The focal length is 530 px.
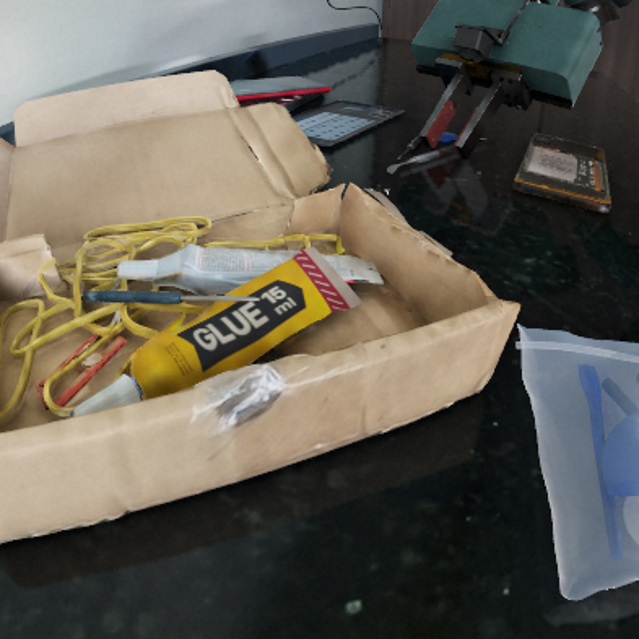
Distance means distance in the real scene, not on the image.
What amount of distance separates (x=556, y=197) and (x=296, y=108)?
28.8cm

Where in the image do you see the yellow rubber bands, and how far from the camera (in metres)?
(18, 306), 0.199 metres

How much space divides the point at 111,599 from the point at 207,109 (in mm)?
319

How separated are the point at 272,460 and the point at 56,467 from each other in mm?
60

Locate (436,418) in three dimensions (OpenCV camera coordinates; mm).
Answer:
(38, 33, 170)

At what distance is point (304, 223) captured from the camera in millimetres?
245

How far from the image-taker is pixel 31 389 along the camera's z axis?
0.536ft

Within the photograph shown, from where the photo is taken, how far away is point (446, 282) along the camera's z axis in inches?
7.62

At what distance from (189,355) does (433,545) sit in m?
0.090

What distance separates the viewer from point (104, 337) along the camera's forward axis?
18.3 cm

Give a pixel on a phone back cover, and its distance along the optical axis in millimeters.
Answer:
(329,122), 454 millimeters

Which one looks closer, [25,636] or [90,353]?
[25,636]

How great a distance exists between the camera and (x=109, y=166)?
0.288 m

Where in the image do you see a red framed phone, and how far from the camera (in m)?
[275,86], 0.514 m

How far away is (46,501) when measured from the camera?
0.120 metres

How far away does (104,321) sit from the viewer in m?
0.197

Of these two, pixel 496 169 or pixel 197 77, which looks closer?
pixel 197 77

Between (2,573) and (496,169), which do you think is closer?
(2,573)

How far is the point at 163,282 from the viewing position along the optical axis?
0.686ft

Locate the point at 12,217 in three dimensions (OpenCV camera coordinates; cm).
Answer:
(-16.9, -5.4, 25.4)
